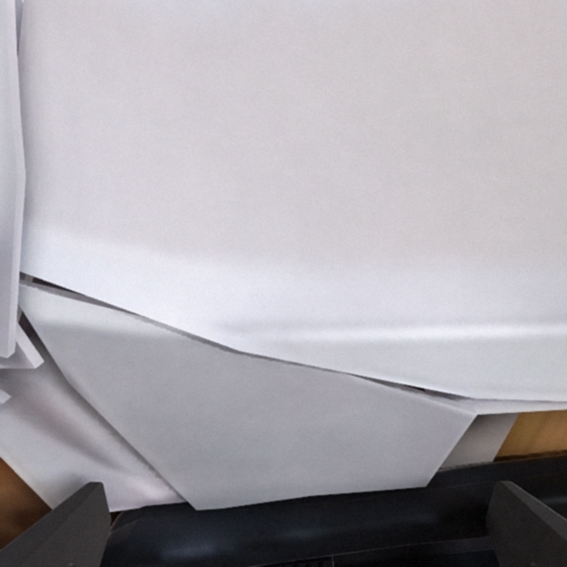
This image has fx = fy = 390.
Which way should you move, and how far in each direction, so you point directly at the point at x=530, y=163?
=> Right: 4.2 cm, up: 7.5 cm
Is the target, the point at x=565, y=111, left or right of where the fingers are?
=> Right
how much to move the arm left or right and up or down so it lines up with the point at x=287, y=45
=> Left: 0.3 cm, up: 9.3 cm
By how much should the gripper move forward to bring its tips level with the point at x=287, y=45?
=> 0.7 cm
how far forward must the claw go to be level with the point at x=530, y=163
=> 0.9 cm
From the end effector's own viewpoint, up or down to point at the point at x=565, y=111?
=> Up
